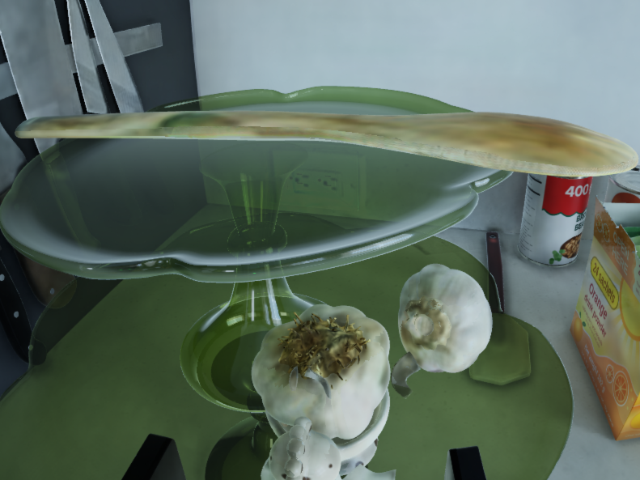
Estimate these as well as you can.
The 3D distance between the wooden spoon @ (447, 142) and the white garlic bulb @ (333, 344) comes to 3.1 inches.
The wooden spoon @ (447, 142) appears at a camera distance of 6.1 inches.
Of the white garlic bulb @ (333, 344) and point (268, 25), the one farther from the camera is point (268, 25).
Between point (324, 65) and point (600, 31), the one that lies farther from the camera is point (324, 65).
